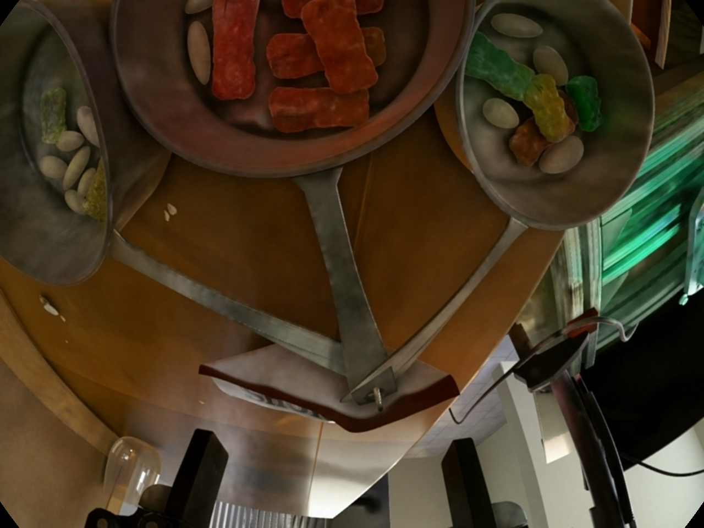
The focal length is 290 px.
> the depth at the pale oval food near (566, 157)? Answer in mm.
69 millimetres
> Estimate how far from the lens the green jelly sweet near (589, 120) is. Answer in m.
0.060 metres
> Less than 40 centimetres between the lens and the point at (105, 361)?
Yes
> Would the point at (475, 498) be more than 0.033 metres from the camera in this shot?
Yes
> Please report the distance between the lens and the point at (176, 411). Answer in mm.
192 millimetres
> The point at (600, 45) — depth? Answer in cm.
4.4 centimetres
